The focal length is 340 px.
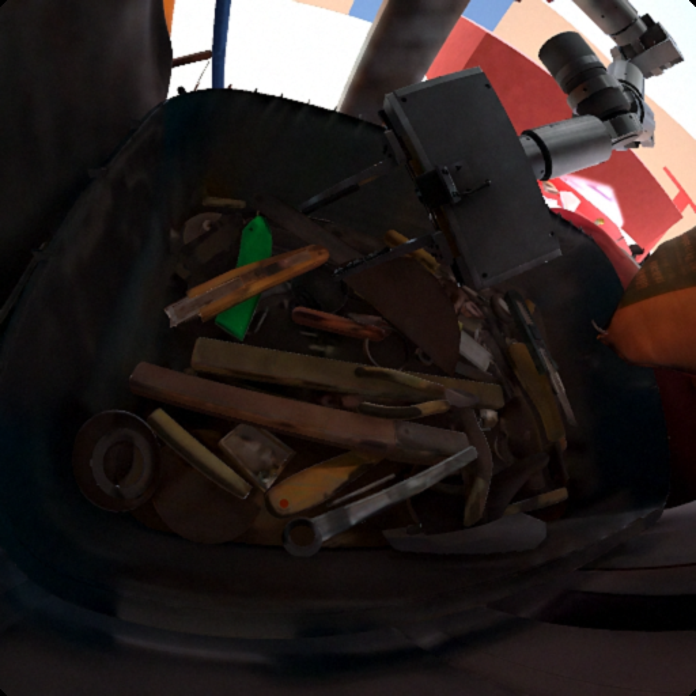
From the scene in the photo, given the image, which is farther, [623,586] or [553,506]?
[553,506]

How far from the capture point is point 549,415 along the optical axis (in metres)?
0.341

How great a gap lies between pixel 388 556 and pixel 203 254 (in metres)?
0.305

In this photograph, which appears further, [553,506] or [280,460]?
[553,506]

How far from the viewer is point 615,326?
32.8cm

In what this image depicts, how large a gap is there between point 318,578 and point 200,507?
0.355 feet

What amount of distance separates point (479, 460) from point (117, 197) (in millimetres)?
345

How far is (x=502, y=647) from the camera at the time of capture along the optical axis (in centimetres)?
11.9

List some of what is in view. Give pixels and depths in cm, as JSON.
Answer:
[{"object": "brown wheel", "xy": [105, 458], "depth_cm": 17.0}, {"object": "yellow handled pliers", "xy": [464, 403], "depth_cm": 30.3}, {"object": "reddish brown flat blade", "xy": [439, 333], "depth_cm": 33.8}]

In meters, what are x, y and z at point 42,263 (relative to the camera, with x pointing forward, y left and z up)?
(0.126, 0.167, 0.046)

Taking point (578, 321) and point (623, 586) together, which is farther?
point (578, 321)

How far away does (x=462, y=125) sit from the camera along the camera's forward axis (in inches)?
7.78

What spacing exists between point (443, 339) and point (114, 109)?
0.384m

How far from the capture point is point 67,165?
0.148 m

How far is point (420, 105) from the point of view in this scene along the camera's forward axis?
0.195 meters

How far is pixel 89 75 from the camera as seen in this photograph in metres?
0.121

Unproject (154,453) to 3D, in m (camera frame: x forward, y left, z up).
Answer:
(0.202, 0.136, -0.074)

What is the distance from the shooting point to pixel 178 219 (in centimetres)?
30.5
